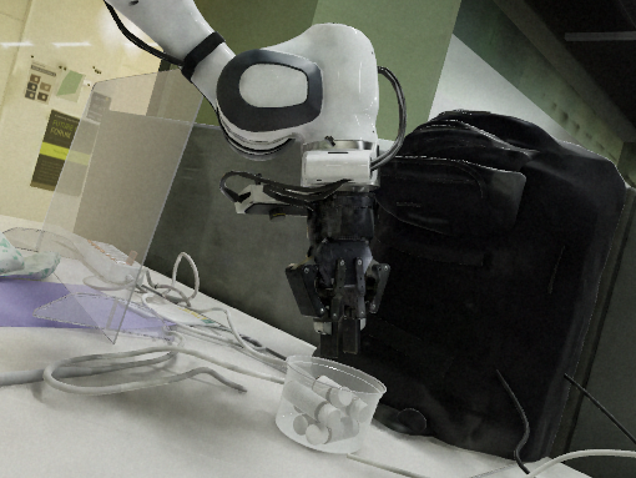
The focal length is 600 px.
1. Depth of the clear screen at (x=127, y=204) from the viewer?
about 914 mm
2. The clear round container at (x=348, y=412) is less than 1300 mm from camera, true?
yes
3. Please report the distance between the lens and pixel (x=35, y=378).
about 591 mm
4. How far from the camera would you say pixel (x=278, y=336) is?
about 1159 mm
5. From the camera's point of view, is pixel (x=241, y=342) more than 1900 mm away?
no
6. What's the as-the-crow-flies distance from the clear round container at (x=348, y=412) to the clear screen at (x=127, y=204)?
about 493 mm
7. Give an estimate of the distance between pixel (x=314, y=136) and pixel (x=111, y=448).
about 356 mm
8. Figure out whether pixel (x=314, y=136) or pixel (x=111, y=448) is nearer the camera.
pixel (x=111, y=448)
